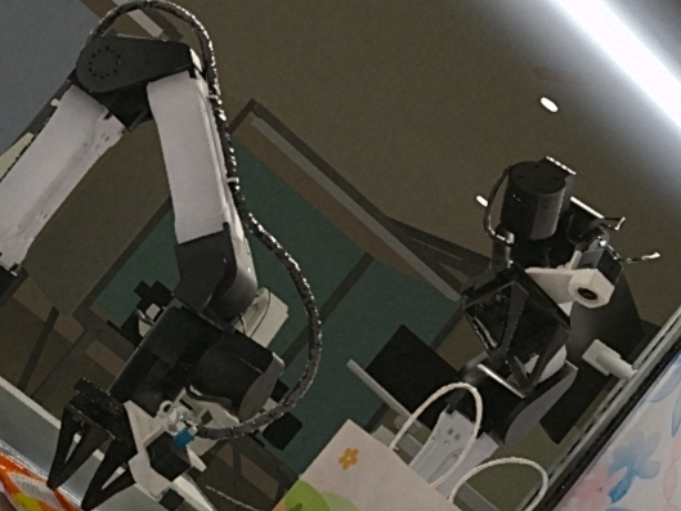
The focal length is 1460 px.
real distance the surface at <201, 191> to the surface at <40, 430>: 0.63 meters
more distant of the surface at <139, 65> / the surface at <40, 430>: the surface at <40, 430>
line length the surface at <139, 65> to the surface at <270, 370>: 0.34 meters
